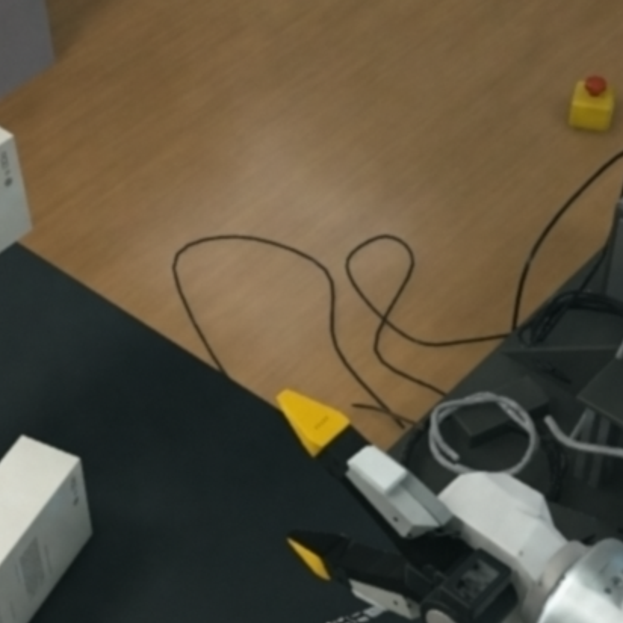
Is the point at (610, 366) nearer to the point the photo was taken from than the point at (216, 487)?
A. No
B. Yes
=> A
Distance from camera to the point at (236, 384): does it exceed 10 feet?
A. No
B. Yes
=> A
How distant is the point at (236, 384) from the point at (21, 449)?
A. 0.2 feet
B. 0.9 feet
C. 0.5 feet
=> B
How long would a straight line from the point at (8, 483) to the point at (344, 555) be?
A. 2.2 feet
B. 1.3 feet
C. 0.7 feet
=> B
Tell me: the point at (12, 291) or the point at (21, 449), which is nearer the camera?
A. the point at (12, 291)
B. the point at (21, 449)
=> B
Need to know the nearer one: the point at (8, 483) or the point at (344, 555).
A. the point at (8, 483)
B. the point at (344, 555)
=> B
